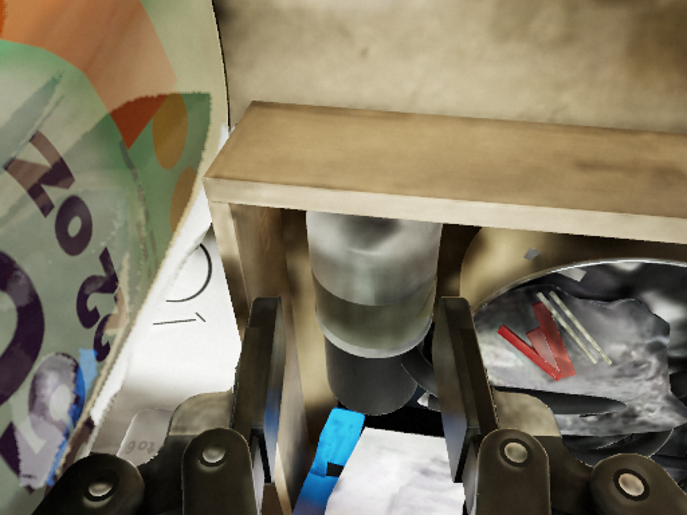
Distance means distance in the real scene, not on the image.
Q1. need distance the spot at column 220, row 177 to the spot at column 129, row 107
A1. 1.0 inches

Q2. Give the 3D distance separating the spot at column 137, row 472 and the spot at column 663, row 90.
A. 5.7 inches
B. 3.0 inches
A2. A

Q3. By how much does the camera's distance to the spot at column 430, row 239 exceed its distance to the spot at column 137, row 472?
A. 5.4 inches
B. 1.9 inches
C. 3.2 inches
D. 1.1 inches
A3. B

Q4. How far does the camera sit from the spot at column 663, row 90?
A. 5.5 inches
B. 2.8 inches
A4. A

Q5. What distance separates the spot at column 129, row 107 from the camera?
A. 2.0 inches
B. 0.9 inches
C. 4.3 inches
A5. C

